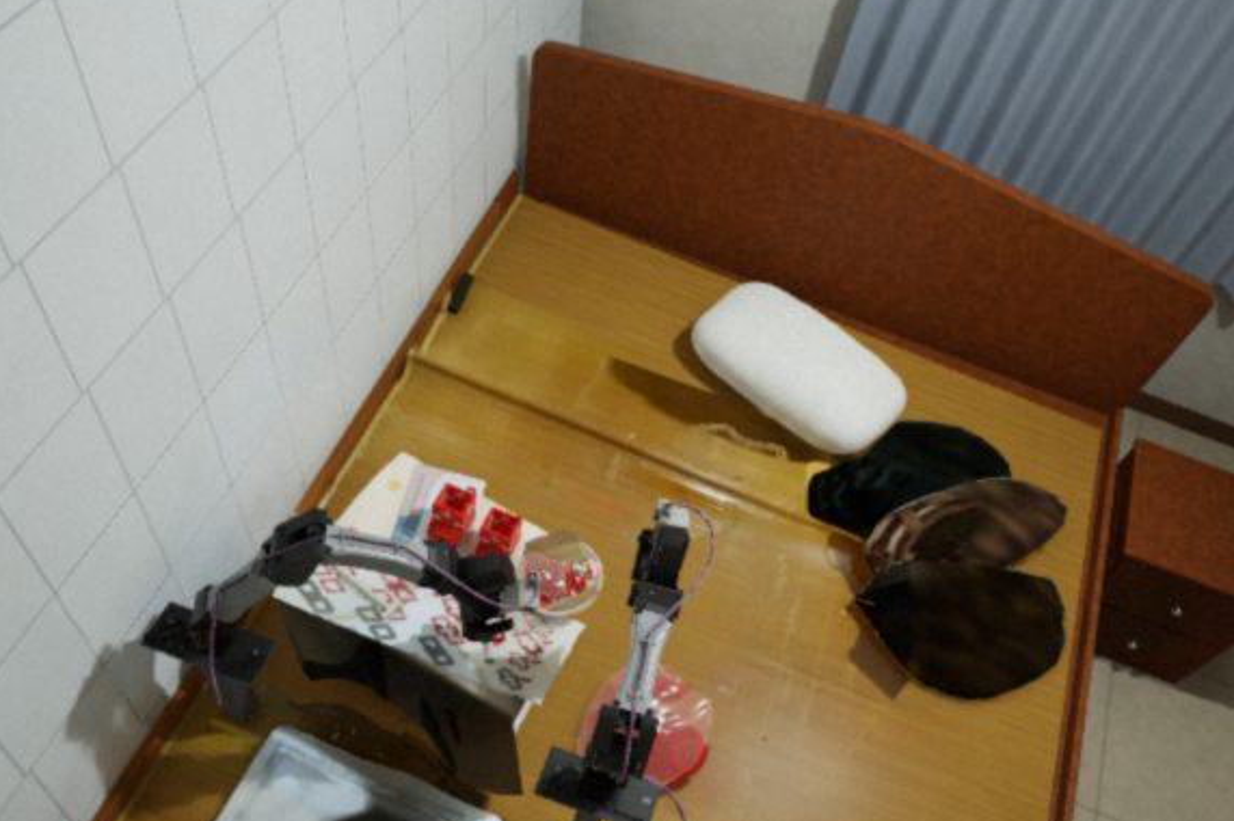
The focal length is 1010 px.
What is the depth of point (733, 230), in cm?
307.7
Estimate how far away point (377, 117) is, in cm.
219.4
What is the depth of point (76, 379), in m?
1.533
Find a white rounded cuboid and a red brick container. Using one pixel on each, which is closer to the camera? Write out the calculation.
White rounded cuboid: pixel (781, 359), depth ≈ 278.2 cm
Red brick container: pixel (450, 515), depth ≈ 208.4 cm
Depths: 208.4 < 278.2
Closer to the camera: red brick container
